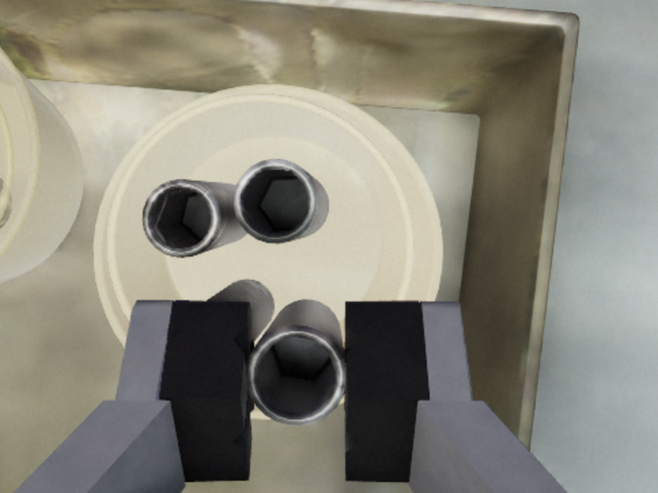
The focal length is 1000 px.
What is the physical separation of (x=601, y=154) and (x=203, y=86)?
4.18 inches

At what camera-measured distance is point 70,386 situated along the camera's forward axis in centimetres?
26.3

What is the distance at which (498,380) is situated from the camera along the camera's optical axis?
0.230m

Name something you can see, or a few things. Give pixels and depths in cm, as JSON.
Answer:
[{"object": "deep socket", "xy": [287, 200], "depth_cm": 23.0}]

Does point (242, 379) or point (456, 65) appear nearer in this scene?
point (242, 379)

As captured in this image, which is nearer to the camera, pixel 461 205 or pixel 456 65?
pixel 456 65

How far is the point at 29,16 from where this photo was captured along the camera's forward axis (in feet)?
0.757

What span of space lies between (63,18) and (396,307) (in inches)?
5.50

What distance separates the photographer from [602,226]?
0.265 metres

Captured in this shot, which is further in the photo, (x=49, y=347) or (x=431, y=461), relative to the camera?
(x=49, y=347)

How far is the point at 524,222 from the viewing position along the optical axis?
0.741 ft

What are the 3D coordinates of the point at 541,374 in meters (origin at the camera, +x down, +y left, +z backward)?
(0.034, -0.056, -0.265)

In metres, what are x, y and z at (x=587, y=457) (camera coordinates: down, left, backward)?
(0.056, -0.068, -0.265)

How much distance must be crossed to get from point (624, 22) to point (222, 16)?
0.110 m

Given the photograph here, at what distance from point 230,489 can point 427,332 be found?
6.12 inches

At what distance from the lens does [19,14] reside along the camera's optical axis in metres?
0.230

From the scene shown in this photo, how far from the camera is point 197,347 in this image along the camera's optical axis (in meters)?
0.120

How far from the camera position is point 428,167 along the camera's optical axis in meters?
0.263
